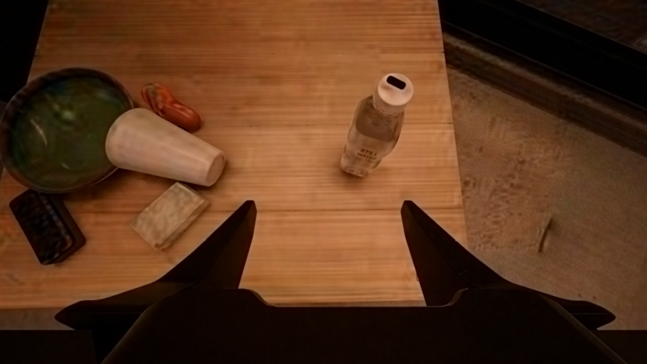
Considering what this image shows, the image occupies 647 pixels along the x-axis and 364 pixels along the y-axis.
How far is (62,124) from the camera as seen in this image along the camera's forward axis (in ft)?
1.293

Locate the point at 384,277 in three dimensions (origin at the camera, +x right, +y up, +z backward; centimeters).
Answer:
(9.8, -15.3, -36.1)

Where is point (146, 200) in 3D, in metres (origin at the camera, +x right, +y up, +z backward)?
(-0.301, -0.031, -0.383)

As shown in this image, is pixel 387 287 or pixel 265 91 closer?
pixel 387 287

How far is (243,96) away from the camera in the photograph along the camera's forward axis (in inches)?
16.57

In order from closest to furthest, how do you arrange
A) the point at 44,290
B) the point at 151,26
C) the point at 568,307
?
the point at 568,307
the point at 44,290
the point at 151,26

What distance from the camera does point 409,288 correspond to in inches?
14.09

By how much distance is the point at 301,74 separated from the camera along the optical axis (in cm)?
43.0

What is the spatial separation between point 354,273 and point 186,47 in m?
0.525

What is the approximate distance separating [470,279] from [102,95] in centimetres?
57.5

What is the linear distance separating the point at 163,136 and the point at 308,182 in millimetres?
224

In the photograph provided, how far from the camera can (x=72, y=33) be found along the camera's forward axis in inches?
17.54

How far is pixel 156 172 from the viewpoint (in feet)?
1.091

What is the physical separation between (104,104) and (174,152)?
0.216 meters

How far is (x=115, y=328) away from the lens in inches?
2.70

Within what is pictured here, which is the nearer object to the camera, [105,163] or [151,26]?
[105,163]

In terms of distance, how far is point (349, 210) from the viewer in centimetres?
38.1
